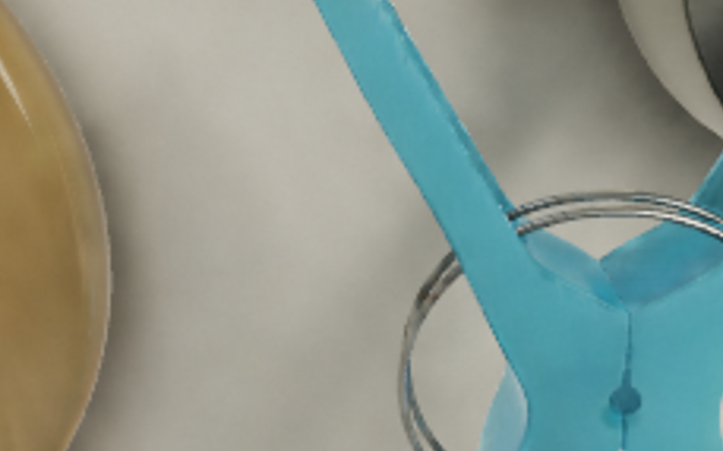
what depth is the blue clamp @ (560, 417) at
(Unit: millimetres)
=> The camera is 149 mm from the blue clamp @ (560, 417).
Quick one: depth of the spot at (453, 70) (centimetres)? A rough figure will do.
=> 22 cm or so.
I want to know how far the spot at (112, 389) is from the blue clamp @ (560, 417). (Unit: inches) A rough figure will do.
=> 5 in
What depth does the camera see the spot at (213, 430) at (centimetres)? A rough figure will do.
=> Around 24 cm.
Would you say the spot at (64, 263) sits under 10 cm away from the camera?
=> No
